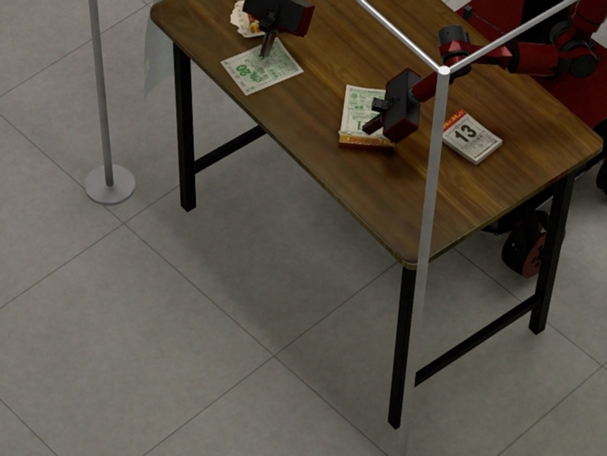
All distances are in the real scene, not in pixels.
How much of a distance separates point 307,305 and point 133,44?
1081 millimetres

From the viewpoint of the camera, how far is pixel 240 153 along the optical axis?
5.332 m

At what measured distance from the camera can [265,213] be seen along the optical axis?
204.63 inches

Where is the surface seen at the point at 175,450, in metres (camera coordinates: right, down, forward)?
(-0.317, 0.551, 4.712)

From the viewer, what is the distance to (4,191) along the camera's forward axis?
5228 mm

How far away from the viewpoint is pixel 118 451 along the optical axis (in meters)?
4.706

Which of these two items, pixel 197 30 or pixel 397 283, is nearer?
pixel 197 30

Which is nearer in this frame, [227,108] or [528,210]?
[528,210]

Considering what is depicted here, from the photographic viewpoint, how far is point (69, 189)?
5.238m

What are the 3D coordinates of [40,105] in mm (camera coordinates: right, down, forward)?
(-753, -350, 5433)

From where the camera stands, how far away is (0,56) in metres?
5.553

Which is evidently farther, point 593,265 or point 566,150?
point 593,265

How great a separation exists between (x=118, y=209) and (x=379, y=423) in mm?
979

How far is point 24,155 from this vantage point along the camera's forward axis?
209.16 inches

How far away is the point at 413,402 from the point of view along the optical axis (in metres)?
4.815

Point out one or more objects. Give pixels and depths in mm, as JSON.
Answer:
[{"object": "green printed paper", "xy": [247, 75], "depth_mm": 4502}]

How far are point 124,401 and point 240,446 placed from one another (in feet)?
1.061

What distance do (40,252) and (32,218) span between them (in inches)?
4.82
